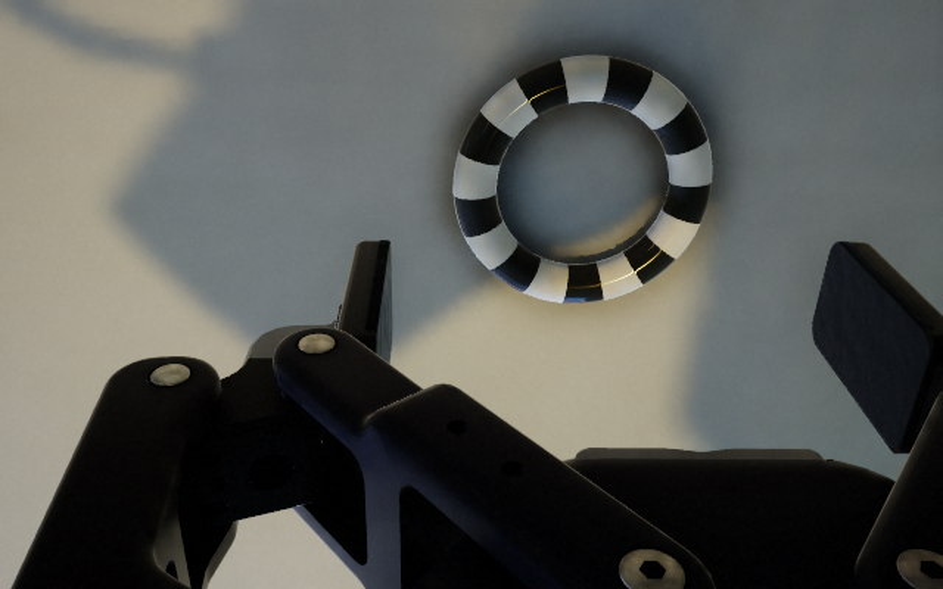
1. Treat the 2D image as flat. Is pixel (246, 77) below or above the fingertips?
above
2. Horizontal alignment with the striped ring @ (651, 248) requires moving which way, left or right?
right
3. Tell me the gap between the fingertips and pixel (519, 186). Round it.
0.04 m
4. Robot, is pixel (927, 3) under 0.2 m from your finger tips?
yes
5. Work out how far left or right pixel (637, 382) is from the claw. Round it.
right 0.02 m
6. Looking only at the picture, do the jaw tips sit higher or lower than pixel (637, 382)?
higher
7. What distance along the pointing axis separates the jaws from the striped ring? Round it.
0.03 m
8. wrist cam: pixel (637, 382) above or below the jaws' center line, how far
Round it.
down 0.06 m
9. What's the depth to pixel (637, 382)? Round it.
0.23 m
